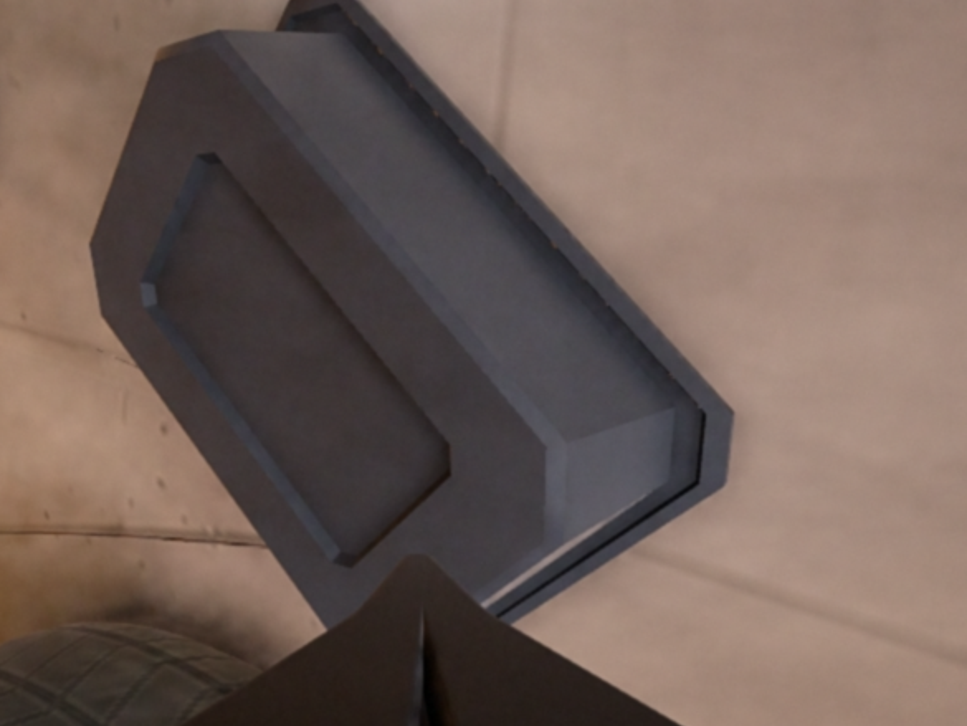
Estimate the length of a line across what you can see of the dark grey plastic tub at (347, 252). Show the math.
True span ≈ 17.8 cm
Edge pixels: (184, 40), (575, 582)
Apparent span = √((575 − 184)² + (582 − 40)²) = 668 px
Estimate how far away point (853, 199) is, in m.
0.14
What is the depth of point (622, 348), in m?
0.17
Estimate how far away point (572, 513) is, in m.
0.14
